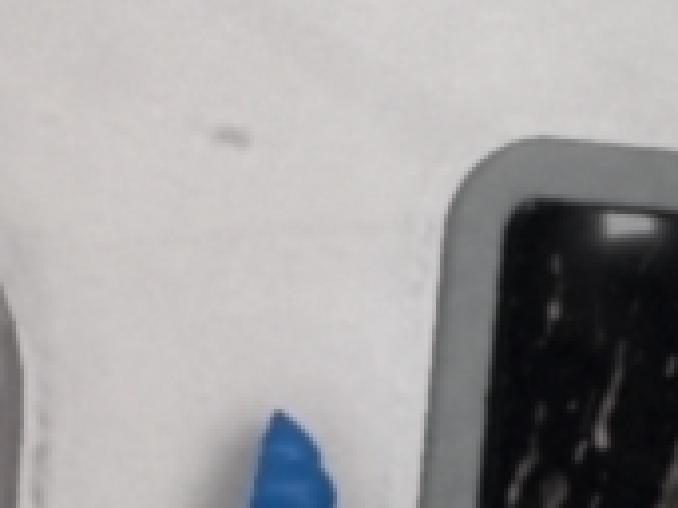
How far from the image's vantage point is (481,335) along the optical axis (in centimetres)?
15.8

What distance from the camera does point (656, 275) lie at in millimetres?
161

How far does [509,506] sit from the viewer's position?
0.156 metres

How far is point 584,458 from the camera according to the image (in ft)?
0.521
